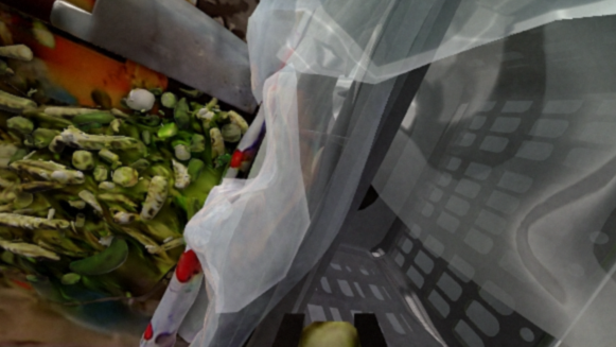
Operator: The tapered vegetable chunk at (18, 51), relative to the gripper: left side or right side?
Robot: left
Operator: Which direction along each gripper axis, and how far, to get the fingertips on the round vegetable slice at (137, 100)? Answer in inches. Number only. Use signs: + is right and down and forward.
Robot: -8.8, -5.9, 6.9
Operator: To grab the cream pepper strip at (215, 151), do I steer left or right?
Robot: left
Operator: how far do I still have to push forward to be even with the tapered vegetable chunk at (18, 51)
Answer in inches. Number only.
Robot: 5.5
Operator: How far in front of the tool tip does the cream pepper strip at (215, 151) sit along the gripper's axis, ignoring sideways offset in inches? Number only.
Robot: 8.5
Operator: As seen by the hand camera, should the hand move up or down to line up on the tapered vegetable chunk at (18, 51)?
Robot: up
